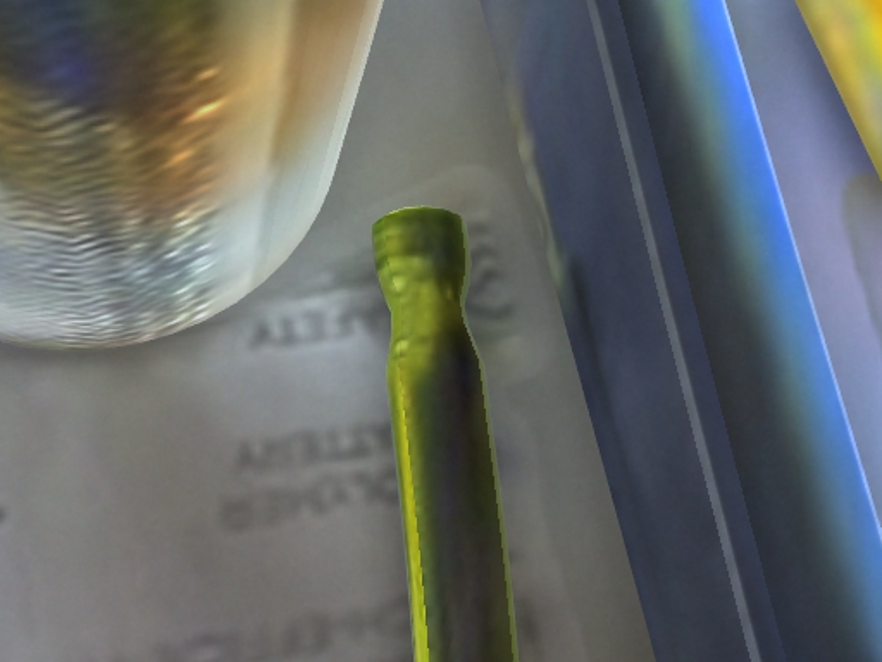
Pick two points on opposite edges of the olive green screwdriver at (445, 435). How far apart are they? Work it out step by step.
Real size: about 1.2 cm
Edges: (392, 441), (492, 431)
Size in pixels = sqrt((492 - 392)^2 + (441 - 431)^2) = 100 px
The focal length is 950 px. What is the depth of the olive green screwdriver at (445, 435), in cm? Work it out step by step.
Distance from the camera = focal length * real size / size in pixels = 950 * 1.2 / 100 = 11.4 cm
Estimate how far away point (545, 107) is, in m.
0.123
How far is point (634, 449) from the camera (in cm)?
11.0
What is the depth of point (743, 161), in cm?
7.0
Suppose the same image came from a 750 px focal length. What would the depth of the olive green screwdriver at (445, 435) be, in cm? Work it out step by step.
Distance from the camera = focal length * real size / size in pixels = 750 * 1.2 / 100 = 9.0 cm
